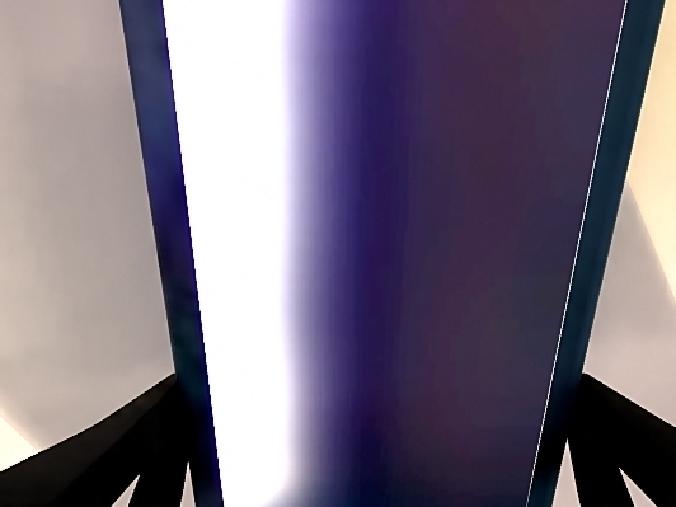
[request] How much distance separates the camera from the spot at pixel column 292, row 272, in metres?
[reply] 0.129
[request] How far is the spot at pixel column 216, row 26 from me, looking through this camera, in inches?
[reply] 4.3
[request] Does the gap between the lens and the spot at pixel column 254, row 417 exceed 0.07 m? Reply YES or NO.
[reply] YES.
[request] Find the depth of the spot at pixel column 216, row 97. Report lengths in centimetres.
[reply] 11.4
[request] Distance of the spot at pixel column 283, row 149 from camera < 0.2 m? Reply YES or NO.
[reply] YES.
